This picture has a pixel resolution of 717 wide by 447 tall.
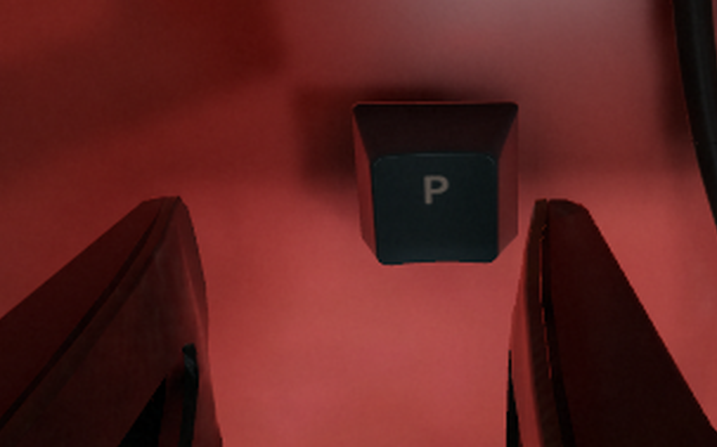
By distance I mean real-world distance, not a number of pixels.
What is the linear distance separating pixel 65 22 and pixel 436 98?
0.129 ft

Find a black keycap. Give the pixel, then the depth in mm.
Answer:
(424, 166), 125 mm

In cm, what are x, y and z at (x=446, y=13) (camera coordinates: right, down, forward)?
(0.9, -2.2, 12.5)

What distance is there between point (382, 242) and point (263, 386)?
3.5 centimetres

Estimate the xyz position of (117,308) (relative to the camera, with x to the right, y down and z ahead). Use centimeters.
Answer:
(-1.6, 0.5, 8.3)

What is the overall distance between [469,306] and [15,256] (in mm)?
53

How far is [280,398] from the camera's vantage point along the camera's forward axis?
0.158 meters

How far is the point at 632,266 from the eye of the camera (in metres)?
0.142

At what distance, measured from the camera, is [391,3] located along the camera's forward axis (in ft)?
0.411

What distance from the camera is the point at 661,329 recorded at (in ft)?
0.484

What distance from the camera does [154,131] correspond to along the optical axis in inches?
5.37

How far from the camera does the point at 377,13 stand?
0.414ft

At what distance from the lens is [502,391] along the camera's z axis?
0.508ft

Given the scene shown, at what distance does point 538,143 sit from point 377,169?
2.0 centimetres

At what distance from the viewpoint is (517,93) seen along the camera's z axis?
130 mm
